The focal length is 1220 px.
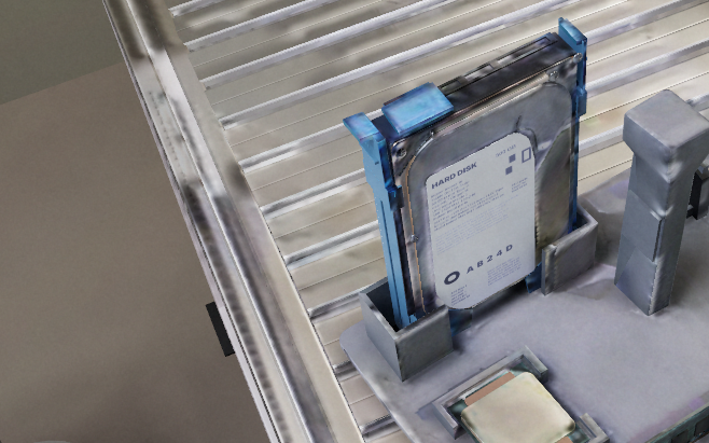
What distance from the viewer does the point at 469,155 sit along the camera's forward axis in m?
0.545

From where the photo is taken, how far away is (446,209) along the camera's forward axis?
1.846ft

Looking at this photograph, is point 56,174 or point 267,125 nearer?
point 267,125

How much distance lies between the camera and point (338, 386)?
63.6 cm

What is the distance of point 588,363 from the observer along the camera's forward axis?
0.617 metres

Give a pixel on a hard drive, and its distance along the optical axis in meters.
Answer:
[500, 203], 0.581 meters

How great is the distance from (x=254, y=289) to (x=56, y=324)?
89.1 cm

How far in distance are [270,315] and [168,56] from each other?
227 millimetres

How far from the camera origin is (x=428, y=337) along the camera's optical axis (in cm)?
61.2

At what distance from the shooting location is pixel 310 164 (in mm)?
736

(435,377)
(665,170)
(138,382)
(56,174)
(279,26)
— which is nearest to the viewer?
(665,170)

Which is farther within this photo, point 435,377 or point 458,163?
point 435,377

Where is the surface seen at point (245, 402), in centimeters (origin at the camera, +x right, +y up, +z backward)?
(-12.6, -20.9, -141.2)

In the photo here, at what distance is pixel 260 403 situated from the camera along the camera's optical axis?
1.233m

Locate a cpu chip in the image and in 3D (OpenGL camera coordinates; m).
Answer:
[522,412], at (0.081, -0.093, -0.590)

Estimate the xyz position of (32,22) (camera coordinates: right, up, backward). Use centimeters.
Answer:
(-44.5, 27.6, -170.4)

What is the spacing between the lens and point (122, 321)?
1.508m

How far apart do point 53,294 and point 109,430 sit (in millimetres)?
224

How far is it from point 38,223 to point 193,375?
344mm
